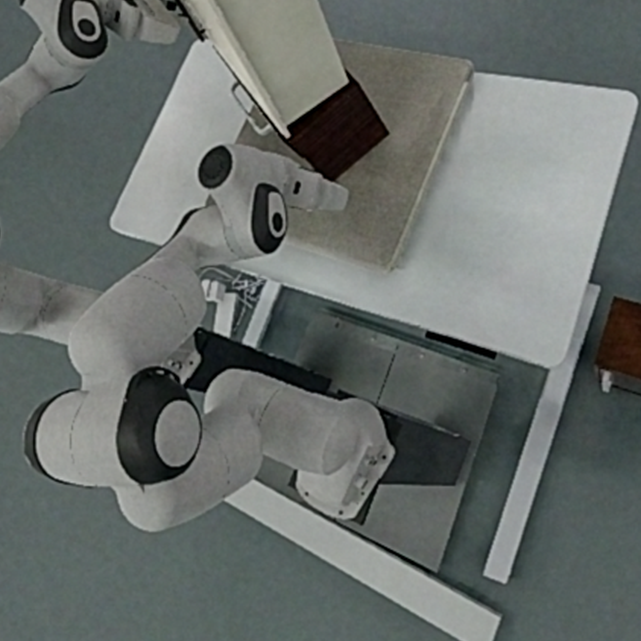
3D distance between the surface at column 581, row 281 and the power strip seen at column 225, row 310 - 1.54 meters
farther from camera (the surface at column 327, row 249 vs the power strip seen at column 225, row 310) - the power strip seen at column 225, row 310
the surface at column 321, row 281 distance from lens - 1.46 meters
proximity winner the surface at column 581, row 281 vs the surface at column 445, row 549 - the surface at column 581, row 281
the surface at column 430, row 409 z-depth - 2.11 meters
